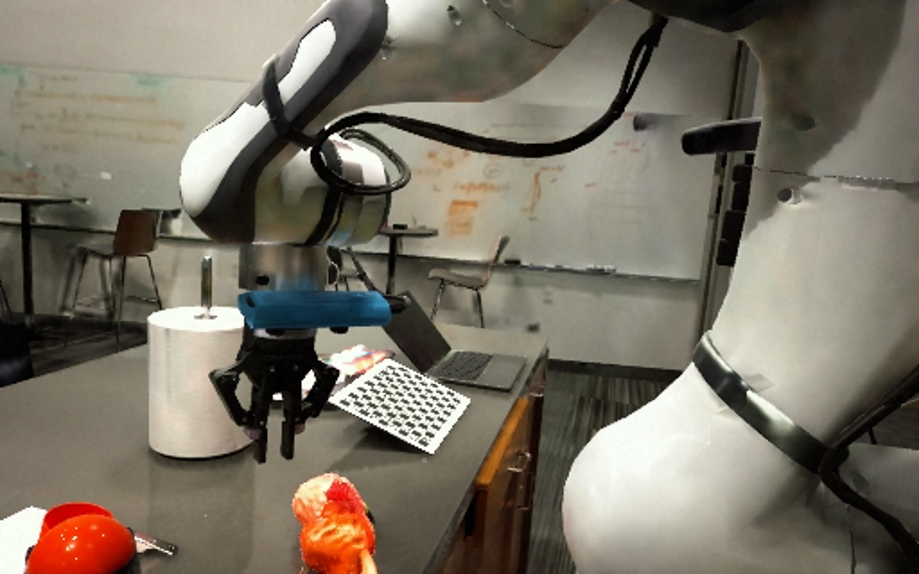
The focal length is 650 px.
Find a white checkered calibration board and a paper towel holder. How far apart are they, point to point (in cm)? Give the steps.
White checkered calibration board: pixel (417, 426), depth ≈ 118.0 cm
Paper towel holder: pixel (207, 264), depth ≈ 104.0 cm
Offset in the image plane ≈ 43.8 cm
Depth offset = 118.0 - 104.0 = 14.0 cm
Straight-line distance = √(offset in the image plane² + depth offset²) = √(43.8² + 14.0²) = 46.0 cm
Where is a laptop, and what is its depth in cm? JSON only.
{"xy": [496, 377], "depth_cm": 154.7}
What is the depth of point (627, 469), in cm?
32.7
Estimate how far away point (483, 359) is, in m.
1.698
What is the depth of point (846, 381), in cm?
27.4
